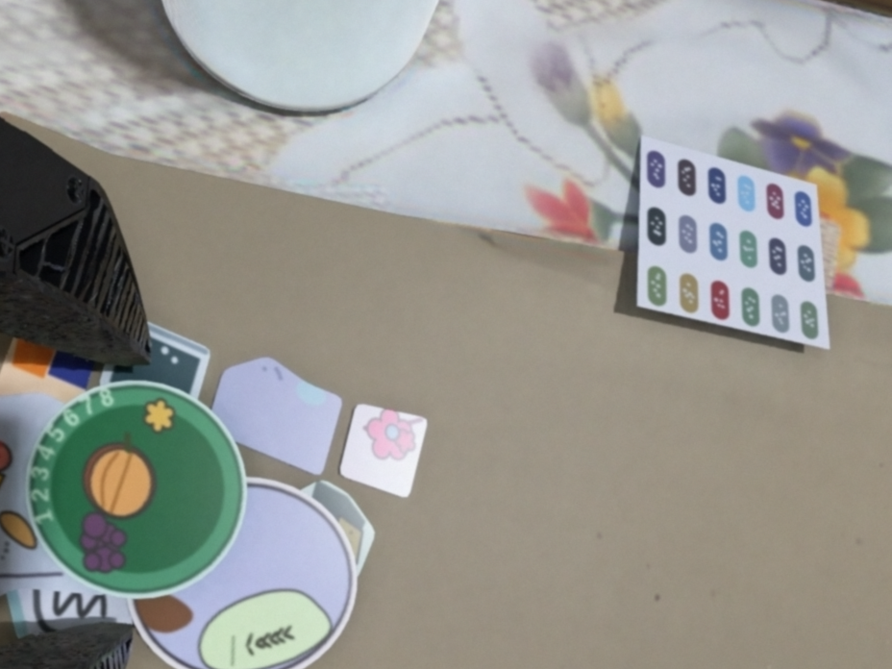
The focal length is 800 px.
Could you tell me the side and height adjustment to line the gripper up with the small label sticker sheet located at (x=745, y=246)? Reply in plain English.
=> Aligning the claw with the small label sticker sheet located at (x=745, y=246) in the gripper frame takes 16.5cm to the right and 7.6cm up.
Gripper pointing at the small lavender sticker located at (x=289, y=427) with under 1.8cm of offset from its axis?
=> No.
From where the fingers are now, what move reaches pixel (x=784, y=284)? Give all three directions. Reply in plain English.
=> Getting the fingertips onto pixel (x=784, y=284) requires moving 17.7cm to the right, 6.4cm up and 6.9cm forward.
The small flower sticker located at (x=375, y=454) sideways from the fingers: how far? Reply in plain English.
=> Compared with the fingertips, the small flower sticker located at (x=375, y=454) sits off to the side by 5.5cm to the right.
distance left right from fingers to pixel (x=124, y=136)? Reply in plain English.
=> Relative to the jaws, the side-to-side position of pixel (x=124, y=136) is 1.2cm to the left.
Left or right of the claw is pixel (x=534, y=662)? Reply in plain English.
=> Measured against the claw, pixel (x=534, y=662) lies right.
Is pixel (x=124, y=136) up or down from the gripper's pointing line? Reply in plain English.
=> In gripper coordinates, pointing straight at pixel (x=124, y=136) requires the gripper to move up.
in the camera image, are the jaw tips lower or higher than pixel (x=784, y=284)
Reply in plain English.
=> In the camera image, the jaw tips appear lower than pixel (x=784, y=284).
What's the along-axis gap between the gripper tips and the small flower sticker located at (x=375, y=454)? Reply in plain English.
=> In the gripper's forward direction, the gap from the tips to the small flower sticker located at (x=375, y=454) measures 2.9cm.
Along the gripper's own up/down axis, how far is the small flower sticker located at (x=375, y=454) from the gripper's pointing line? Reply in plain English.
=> Relative to where the jaws point in the wrist view, the small flower sticker located at (x=375, y=454) is 1.0cm up.
